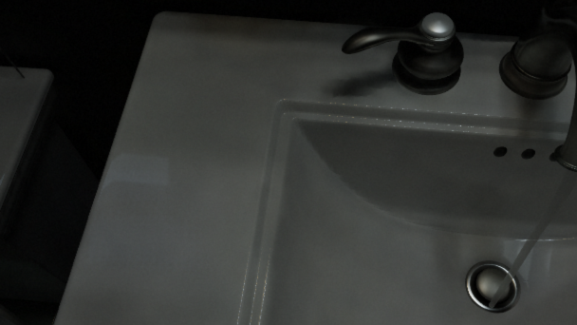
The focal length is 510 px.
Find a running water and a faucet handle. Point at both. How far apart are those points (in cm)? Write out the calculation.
Running water: at (539, 229), depth ≈ 43.3 cm
Faucet handle: at (436, 24), depth ≈ 42.9 cm
Difference in the image plane ≈ 19.4 cm
Depth difference = 43.3 - 42.9 = 0.4 cm
Straight-line distance = √(difference in the image plane² + depth difference²) = √(19.4² + 0.4²) = 19.4 cm
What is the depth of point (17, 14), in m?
0.555
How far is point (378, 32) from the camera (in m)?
0.414
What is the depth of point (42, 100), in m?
0.599
